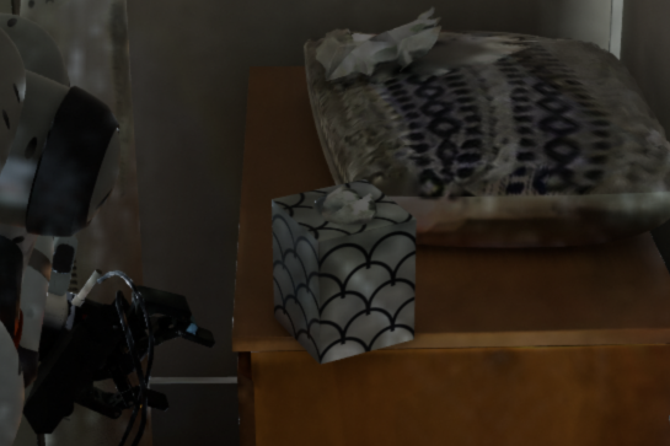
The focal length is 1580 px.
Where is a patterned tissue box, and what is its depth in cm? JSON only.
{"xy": [374, 309], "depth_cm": 157.1}
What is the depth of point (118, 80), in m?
2.101
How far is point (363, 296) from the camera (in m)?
1.559
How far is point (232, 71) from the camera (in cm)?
248.4
